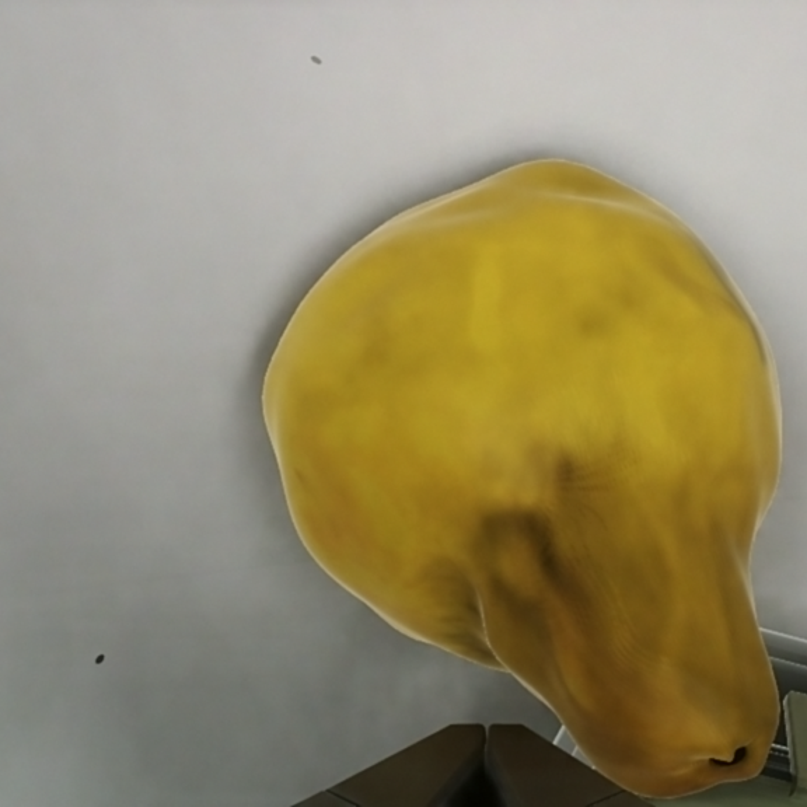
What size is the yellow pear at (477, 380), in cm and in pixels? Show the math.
Real span ≈ 6.9 cm
Opposite edges: (326, 273), (750, 573)
Span in the image = sqrt((750 - 326)^2 + (573 - 273)^2) = 519 px
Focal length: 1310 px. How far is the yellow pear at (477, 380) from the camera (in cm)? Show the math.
Depth = focal length * real span / span in the image = 1310 * 6.9 / 519 = 17.4 cm
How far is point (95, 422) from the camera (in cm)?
22.9
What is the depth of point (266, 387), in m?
0.183
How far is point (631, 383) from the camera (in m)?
0.164
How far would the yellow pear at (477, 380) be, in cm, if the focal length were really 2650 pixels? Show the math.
Depth = focal length * real span / span in the image = 2650 * 6.9 / 519 = 35.2 cm
